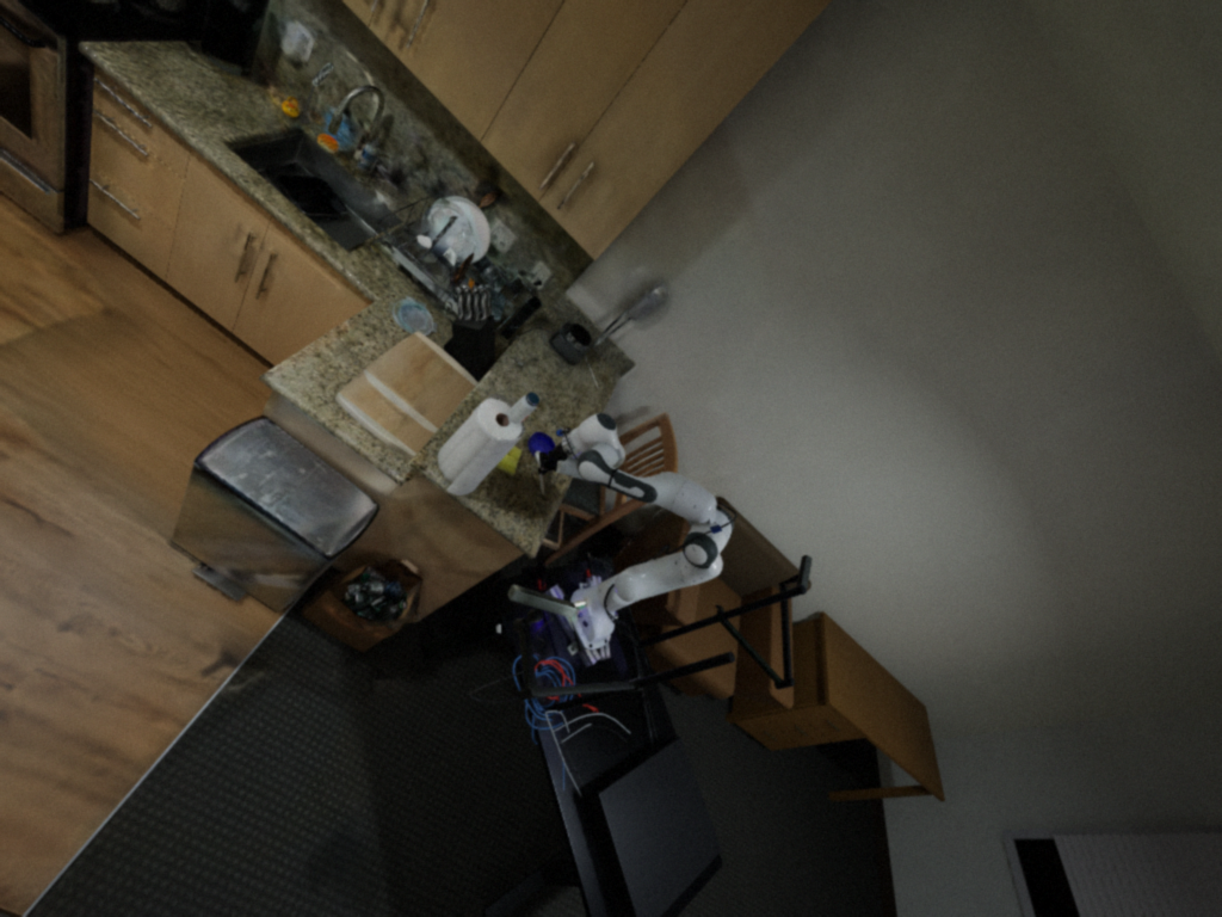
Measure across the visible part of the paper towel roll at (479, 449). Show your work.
Actual size ≈ 15.2 cm
Endpoints: (458, 429), (496, 464)
Size in pixels = √((496 - 458)² + (464 - 429)²) = 52 px
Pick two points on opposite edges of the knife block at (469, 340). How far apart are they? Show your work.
Actual size ≈ 21.1 cm
Endpoints: (469, 319), (469, 373)
Size in pixels = 373 - 319 = 54 px
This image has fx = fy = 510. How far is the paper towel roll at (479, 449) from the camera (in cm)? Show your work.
Distance from the camera = focal length × actual size / size in pixels = 510 × 15.2 / 52 = 149.1 cm
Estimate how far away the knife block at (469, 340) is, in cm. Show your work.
Distance from the camera = focal length × actual size / size in pixels = 510 × 21.1 / 54 = 199.3 cm
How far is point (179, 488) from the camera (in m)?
1.940
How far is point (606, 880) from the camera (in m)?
1.571
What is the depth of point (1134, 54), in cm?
115.3
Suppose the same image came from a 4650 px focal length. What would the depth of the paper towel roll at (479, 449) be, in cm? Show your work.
Distance from the camera = focal length × actual size / size in pixels = 4650 × 15.2 / 52 = 1359.2 cm
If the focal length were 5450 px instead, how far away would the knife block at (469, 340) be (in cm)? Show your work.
Distance from the camera = focal length × actual size / size in pixels = 5450 × 21.1 / 54 = 2129.5 cm
